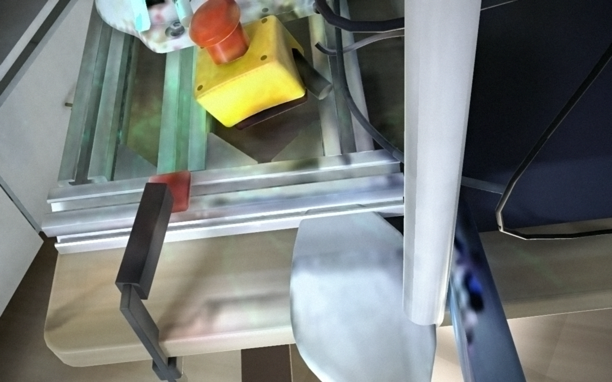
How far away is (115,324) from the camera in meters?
0.467

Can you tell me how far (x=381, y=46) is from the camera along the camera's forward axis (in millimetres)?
617

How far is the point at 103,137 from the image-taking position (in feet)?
1.699

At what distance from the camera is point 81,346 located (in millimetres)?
459

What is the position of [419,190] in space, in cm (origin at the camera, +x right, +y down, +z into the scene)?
(5.5, 0.0, 31.8)

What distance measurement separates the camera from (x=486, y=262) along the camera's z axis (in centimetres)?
41.9

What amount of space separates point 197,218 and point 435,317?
7.24 inches

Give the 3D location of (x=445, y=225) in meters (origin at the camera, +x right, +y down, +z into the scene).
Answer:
(0.073, 0.018, 0.340)

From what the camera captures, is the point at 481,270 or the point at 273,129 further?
the point at 273,129

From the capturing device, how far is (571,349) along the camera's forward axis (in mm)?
1159

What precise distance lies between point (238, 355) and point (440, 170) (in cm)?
98.5

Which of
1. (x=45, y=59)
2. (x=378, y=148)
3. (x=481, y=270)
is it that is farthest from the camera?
(x=45, y=59)

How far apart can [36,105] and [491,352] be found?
1.050 metres

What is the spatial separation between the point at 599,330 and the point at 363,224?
0.874 m

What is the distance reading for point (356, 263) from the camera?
464 mm

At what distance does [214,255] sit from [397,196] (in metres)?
0.143

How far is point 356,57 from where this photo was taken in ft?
1.822

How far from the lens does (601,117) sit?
0.444 metres

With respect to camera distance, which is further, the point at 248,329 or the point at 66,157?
the point at 66,157

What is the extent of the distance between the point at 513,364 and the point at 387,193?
0.151m

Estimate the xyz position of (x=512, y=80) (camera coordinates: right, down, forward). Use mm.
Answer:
(149, -79, 473)

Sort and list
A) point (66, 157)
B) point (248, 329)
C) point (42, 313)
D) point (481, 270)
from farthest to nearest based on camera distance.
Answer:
point (42, 313)
point (66, 157)
point (248, 329)
point (481, 270)

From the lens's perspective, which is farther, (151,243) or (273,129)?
(273,129)
